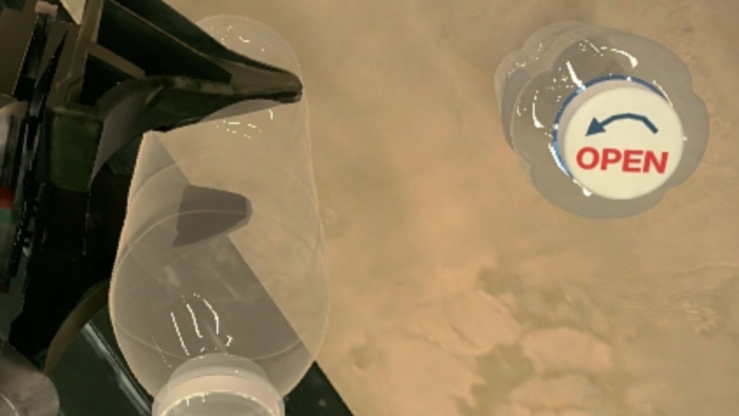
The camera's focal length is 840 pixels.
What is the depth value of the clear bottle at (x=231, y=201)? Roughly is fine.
9 inches

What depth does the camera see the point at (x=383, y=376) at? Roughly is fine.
17 inches

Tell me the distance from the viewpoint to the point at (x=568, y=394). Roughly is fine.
17 inches

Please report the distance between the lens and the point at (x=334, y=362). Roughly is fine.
18 inches

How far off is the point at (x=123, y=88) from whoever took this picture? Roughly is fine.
8 inches

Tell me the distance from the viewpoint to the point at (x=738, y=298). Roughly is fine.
16 inches

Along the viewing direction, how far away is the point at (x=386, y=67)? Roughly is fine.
16 inches

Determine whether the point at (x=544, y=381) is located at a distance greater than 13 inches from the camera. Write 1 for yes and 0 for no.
1

